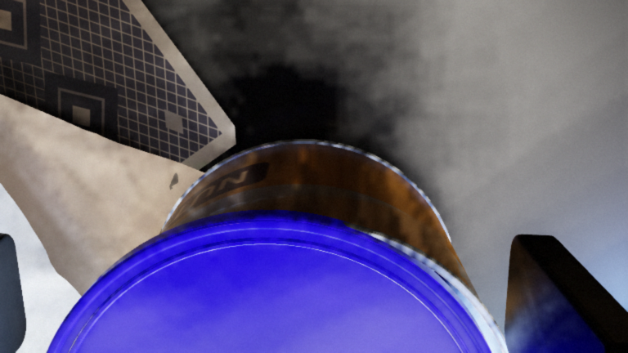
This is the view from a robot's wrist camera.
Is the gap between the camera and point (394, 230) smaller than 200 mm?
yep
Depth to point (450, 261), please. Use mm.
124 mm.
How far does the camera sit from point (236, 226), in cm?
About 10.5 cm from the camera.
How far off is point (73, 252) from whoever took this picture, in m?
Its depth is about 0.174 m.
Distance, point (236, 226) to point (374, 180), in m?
That's roughly 0.049 m.
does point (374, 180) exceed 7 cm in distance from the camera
yep
